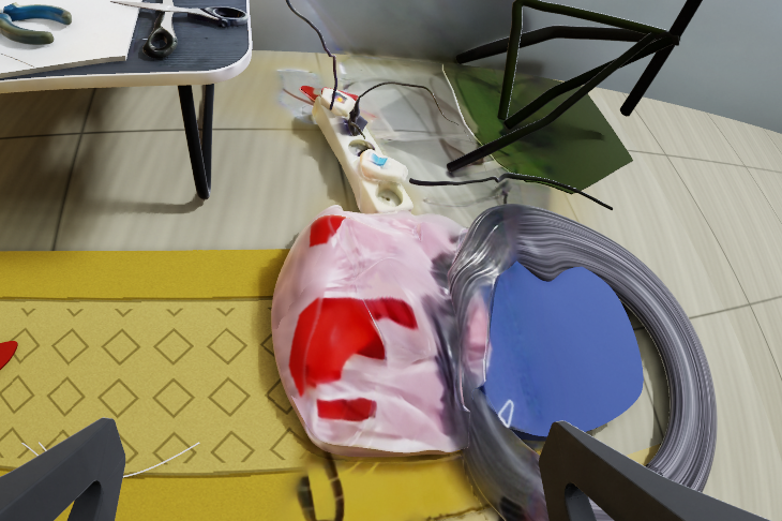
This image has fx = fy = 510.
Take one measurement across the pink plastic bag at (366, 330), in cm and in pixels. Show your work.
Real size ~ 21.0 cm
Edge pixels: (272, 331), (458, 330)
Size in the image = sqrt((458 - 272)**2 + (331 - 330)**2) = 186 px
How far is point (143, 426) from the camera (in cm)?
48.0
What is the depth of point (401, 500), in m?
0.478
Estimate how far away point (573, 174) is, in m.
0.849
